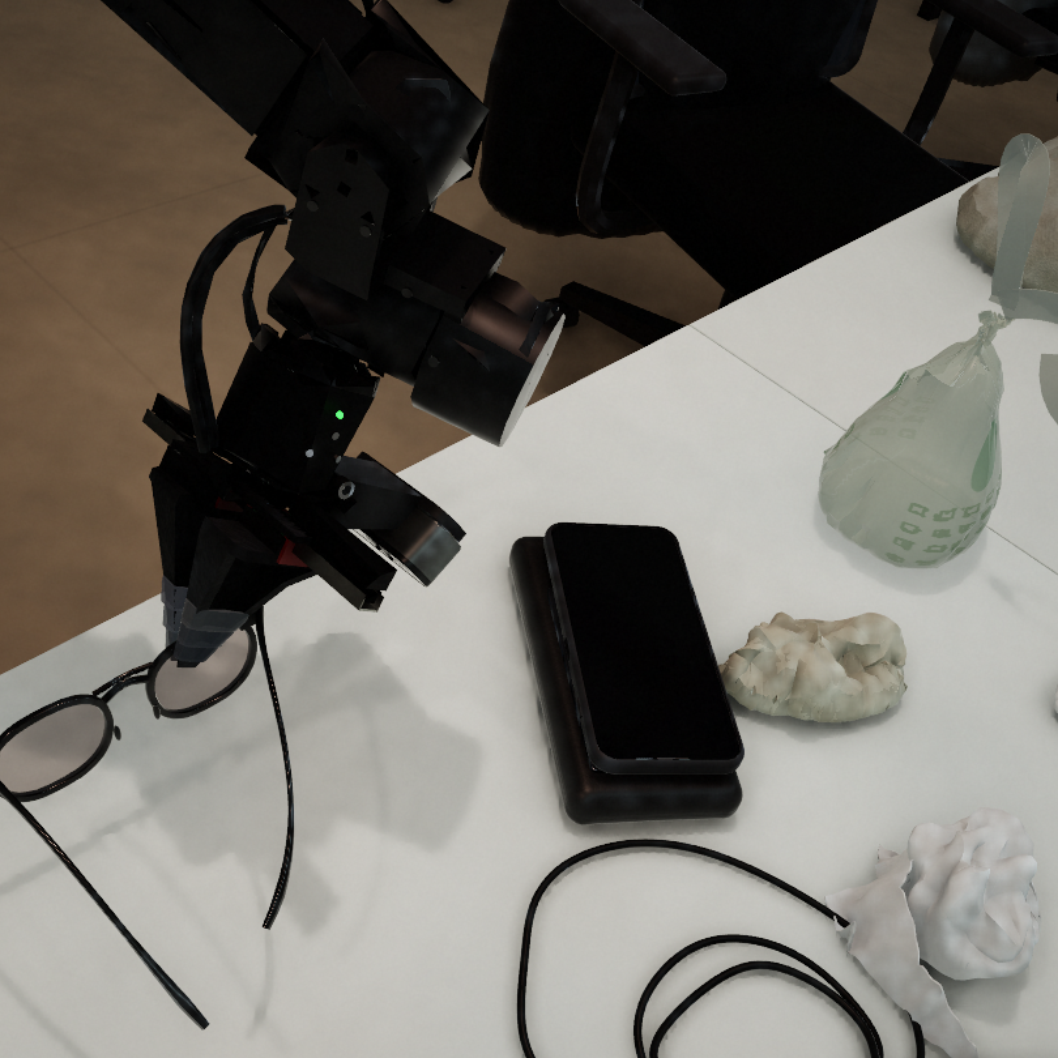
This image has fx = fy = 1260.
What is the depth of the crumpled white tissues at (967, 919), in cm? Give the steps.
True size ≈ 9.1 cm
Edge pixels: (886, 993), (1035, 860)
Size in the image = sqrt((1035 - 886)^2 + (993 - 860)^2) = 200 px
Distance from the camera = focal length * true size / size in the image = 1260 * 9.1 / 200 = 57.3 cm
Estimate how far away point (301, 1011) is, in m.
0.536
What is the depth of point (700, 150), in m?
1.722
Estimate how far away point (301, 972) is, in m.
0.549
